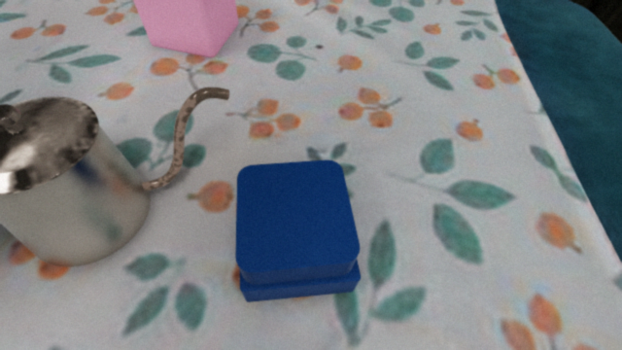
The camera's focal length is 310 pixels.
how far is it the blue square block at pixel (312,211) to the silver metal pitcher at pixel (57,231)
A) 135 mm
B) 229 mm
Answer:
A
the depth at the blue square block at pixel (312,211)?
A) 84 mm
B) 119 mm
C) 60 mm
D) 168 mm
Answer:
D
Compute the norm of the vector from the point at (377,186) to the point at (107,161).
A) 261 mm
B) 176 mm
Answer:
B
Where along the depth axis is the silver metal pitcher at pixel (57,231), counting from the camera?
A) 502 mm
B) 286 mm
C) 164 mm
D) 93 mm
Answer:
C
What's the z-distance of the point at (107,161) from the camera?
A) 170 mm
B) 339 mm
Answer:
A
